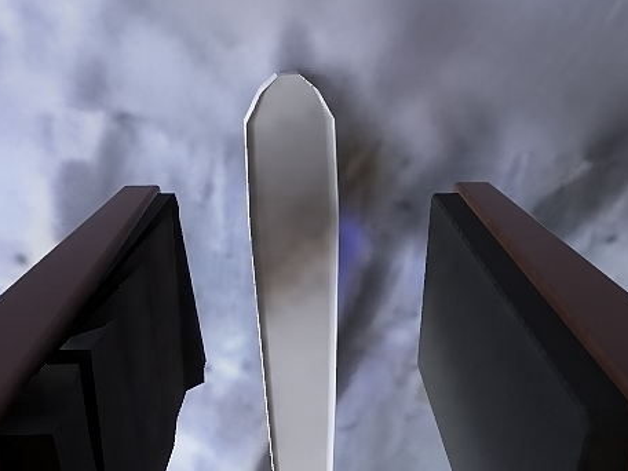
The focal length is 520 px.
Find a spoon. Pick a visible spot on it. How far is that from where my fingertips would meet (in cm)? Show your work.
Where the fingertips would meet: at (307, 284), depth ≈ 6.6 cm
Spoon: at (306, 313), depth ≈ 7.7 cm
Ahead = object depth − fingertip depth = 7.7 − 6.6 = 1.1 cm
Right of the fingertips ≈ 0.0 cm
Down from the fingertips ≈ 0.7 cm
Total distance = √(ahead² + right² + down²) = √(1.1² + 0.0² + 0.7²) = 1.3 cm
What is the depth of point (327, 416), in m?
0.083
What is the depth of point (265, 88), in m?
0.067
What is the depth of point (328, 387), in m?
0.082
